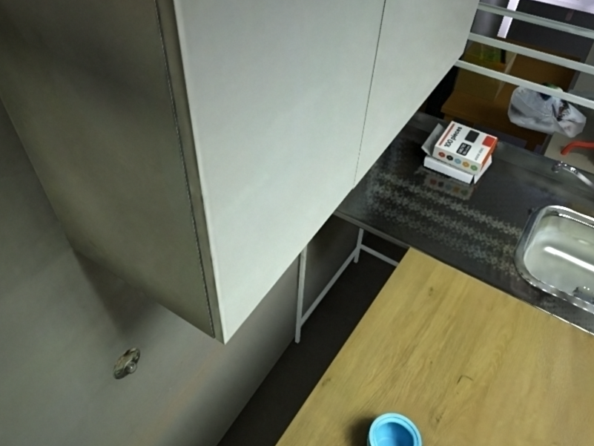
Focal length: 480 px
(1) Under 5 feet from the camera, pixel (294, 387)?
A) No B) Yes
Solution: A) No
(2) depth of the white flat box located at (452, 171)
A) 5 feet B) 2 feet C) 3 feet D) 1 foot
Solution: A) 5 feet
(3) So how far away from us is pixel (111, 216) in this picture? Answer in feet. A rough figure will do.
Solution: 2 feet
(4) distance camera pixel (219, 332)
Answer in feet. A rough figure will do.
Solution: 2 feet
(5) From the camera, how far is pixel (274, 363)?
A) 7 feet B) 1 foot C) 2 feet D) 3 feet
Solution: A) 7 feet
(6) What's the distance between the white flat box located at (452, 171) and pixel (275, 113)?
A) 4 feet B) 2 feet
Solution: A) 4 feet
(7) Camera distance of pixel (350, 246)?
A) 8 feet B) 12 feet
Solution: A) 8 feet
